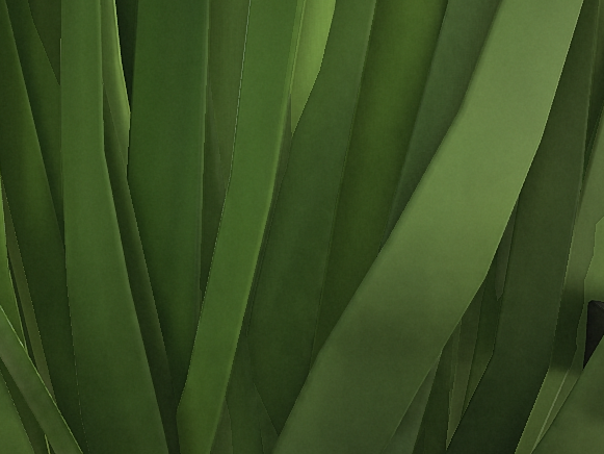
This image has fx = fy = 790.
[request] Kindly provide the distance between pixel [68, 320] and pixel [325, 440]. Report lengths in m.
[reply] 0.032 m
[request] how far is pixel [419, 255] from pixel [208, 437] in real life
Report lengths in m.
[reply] 0.030 m
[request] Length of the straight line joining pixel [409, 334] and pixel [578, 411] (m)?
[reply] 0.021 m
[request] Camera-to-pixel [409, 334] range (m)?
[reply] 0.074 m
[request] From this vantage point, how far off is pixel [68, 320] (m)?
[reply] 0.088 m
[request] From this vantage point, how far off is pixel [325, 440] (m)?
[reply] 0.081 m
